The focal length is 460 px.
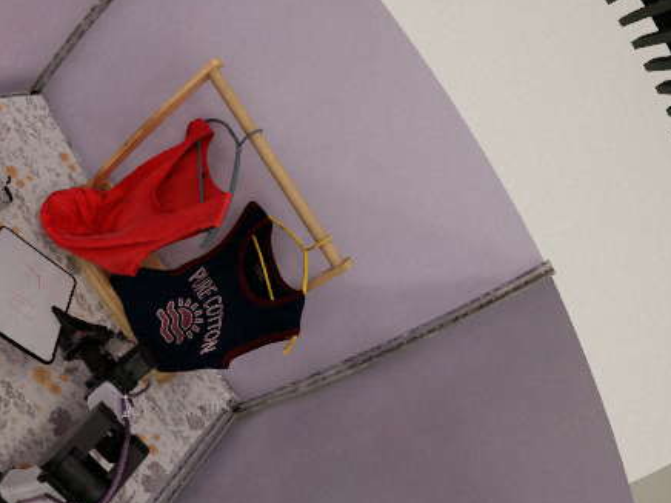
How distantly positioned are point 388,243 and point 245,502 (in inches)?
25.91

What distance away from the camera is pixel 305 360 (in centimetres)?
124.1

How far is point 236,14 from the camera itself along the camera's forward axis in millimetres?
979

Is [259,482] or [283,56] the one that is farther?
[283,56]

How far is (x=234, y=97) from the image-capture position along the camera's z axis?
2.996 feet

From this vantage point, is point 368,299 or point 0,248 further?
point 368,299

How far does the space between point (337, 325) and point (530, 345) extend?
1.717 ft

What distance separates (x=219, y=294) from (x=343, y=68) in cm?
59.0

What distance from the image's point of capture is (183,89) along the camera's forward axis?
92.5cm

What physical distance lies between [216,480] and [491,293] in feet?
2.610

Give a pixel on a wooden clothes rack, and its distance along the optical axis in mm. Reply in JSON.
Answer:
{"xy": [214, 76], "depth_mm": 903}

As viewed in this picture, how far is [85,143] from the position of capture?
1212 mm

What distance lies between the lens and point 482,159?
0.952m

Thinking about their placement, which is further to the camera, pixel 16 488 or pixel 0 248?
pixel 0 248

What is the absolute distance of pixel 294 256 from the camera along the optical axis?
114.5 cm

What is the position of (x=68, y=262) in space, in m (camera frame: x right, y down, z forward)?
(-0.673, 0.034, 1.030)

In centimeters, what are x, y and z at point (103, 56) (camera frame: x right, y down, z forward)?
(-65.0, -54.8, 110.3)

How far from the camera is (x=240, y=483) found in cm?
93.5
